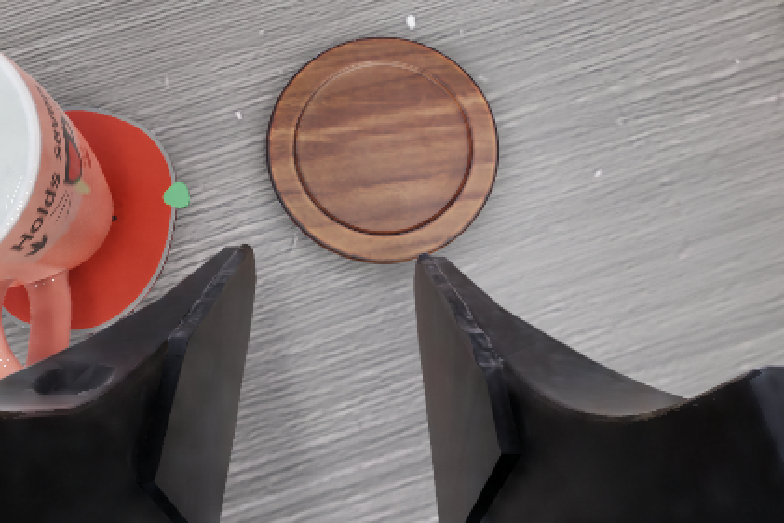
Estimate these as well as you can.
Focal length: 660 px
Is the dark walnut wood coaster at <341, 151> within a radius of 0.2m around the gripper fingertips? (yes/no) Yes.
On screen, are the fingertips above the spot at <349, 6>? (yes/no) No.
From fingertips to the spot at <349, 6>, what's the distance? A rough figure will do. Approx. 6in.
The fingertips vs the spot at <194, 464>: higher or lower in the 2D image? Higher.
